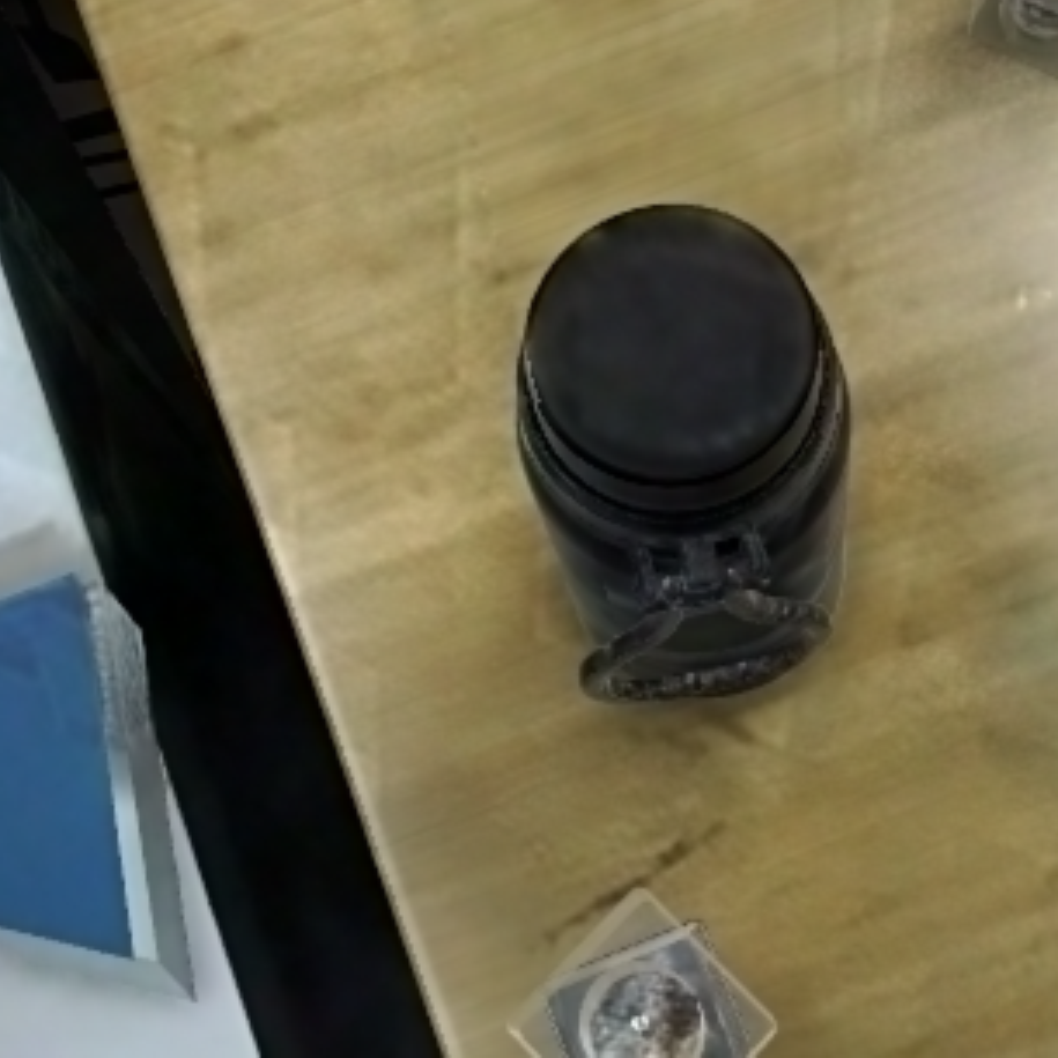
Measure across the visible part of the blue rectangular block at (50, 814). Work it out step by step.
True size ~ 11.7 cm
Opposite edges: (18, 593), (74, 970)
Apparent size = sqrt((74 - 18)**2 + (970 - 593)**2) = 381 px
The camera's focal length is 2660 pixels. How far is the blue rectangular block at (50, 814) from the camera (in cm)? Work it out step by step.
Depth = focal length * true size / apparent size = 2660 * 11.7 / 381 = 81.7 cm
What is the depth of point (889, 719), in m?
0.800
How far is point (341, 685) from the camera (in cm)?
81.3
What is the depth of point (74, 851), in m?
0.807
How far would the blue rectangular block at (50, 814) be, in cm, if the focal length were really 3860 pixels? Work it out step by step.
Depth = focal length * true size / apparent size = 3860 * 11.7 / 381 = 118.5 cm
